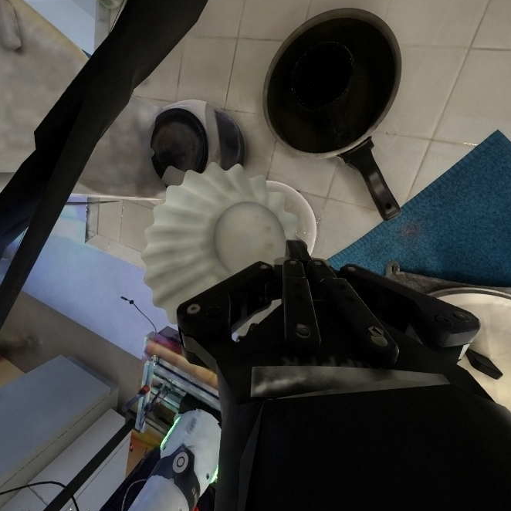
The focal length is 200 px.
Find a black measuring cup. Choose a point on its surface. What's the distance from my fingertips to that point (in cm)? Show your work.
Where the fingertips would meet: at (294, 250), depth ~ 16.9 cm
Black measuring cup: at (325, 79), depth ~ 31.2 cm
Ahead = object depth - fingertip depth = 31.2 - 16.9 = 14.3 cm
Right of the fingertips ~ 7.3 cm
Down from the fingertips ~ -25.8 cm
Straight-line distance = sqrt(ahead**2 + right**2 + down**2) = sqrt(14.3**2 + 7.3**2 + (-25.8)**2) = 30.4 cm
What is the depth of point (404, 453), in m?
0.03
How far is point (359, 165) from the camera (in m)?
0.27
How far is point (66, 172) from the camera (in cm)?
2.2
